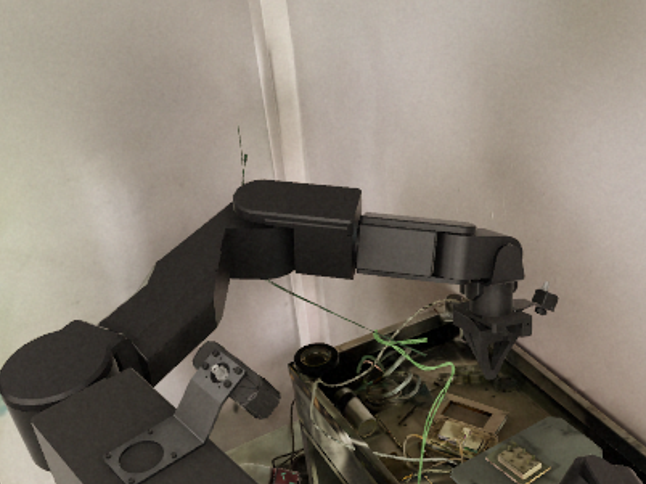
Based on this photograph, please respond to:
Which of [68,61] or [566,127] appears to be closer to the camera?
[566,127]

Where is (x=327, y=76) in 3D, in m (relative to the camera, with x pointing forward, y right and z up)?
(1.776, 0.008, 0.341)

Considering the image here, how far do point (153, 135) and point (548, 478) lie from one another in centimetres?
118.1

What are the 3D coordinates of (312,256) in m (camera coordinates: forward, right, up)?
(1.111, -0.014, -0.019)

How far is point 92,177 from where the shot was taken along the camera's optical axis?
190.1 centimetres

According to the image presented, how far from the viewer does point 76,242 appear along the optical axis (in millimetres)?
1951

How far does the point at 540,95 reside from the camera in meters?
1.174

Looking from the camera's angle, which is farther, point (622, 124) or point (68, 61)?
point (68, 61)

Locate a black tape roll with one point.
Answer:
(335, 359)

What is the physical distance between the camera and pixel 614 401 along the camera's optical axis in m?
1.236

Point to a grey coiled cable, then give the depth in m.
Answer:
[378,393], 1.427 m

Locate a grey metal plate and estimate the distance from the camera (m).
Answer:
(566, 439), 1.190 m

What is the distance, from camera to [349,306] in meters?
2.082

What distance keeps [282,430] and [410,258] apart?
1242 millimetres

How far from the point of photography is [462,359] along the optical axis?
1.510 m

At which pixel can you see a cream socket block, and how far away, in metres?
(508, 455), 1.156 metres

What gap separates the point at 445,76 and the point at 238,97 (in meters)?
0.710

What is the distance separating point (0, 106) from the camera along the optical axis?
1.757 m

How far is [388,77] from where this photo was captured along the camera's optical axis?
1.544 metres

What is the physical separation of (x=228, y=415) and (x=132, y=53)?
104.3 centimetres

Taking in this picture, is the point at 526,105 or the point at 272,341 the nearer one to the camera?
the point at 526,105
